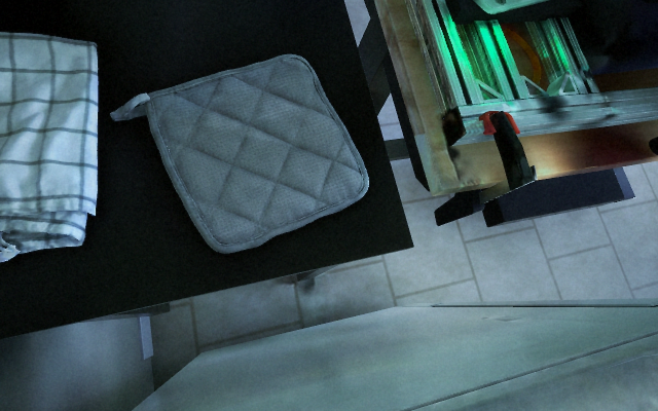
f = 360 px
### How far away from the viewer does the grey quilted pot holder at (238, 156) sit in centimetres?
42 cm

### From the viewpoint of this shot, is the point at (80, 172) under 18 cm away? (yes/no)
no

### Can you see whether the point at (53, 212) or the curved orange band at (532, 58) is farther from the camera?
the curved orange band at (532, 58)

